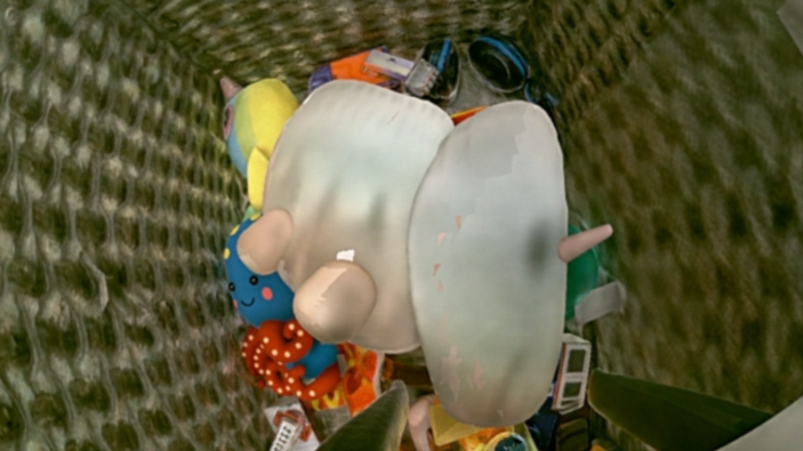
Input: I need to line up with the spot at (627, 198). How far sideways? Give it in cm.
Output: right: 11.3 centimetres
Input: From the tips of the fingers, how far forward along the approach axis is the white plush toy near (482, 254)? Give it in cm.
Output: 1.2 centimetres
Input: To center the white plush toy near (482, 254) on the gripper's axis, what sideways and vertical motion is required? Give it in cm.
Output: left: 0.9 centimetres / up: 6.7 centimetres
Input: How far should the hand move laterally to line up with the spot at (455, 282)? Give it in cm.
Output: left: 2.2 centimetres
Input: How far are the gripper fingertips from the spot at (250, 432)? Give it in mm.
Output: 246 millimetres
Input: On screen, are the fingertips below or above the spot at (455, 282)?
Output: below
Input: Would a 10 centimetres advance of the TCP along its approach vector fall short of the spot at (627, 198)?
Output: no
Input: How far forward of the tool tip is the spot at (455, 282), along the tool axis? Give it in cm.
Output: 1.3 centimetres
